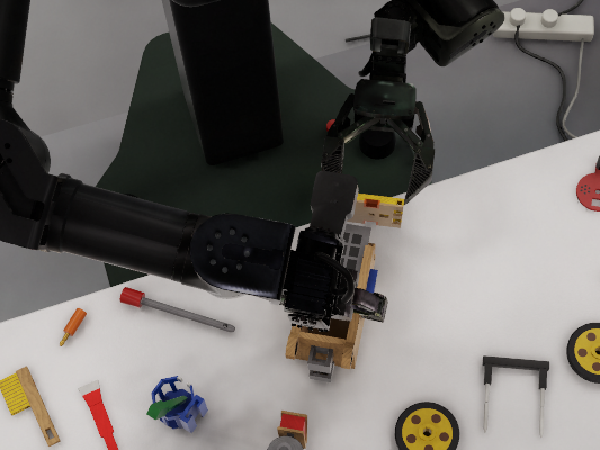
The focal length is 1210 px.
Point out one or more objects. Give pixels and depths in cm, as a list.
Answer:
- wheel [579,360]: 151.9 cm
- board [373,204]: 153.3 cm
- red disc [583,190]: 163.6 cm
- power strip [524,25]: 266.1 cm

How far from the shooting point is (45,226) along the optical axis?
123.9 cm

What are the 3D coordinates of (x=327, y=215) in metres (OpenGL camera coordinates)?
(0.030, 0.011, -1.343)

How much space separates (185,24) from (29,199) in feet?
2.263

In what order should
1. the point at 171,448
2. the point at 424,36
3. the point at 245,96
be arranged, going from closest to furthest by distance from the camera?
the point at 171,448 → the point at 424,36 → the point at 245,96

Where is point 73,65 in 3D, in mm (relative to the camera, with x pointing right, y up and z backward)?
(-505, 356, -2711)

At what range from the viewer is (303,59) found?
2321 millimetres

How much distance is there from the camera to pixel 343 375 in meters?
1.539

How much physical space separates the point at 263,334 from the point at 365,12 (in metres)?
1.339

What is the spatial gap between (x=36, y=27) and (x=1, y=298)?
2.185ft

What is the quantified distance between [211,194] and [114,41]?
696 mm

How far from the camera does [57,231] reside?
1243 millimetres

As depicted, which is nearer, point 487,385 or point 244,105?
point 487,385

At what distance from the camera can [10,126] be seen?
1209 millimetres

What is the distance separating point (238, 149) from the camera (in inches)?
86.60

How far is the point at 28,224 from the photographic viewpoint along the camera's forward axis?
120.5 cm

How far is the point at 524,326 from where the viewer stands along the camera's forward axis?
1.557m

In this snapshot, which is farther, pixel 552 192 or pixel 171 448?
pixel 552 192
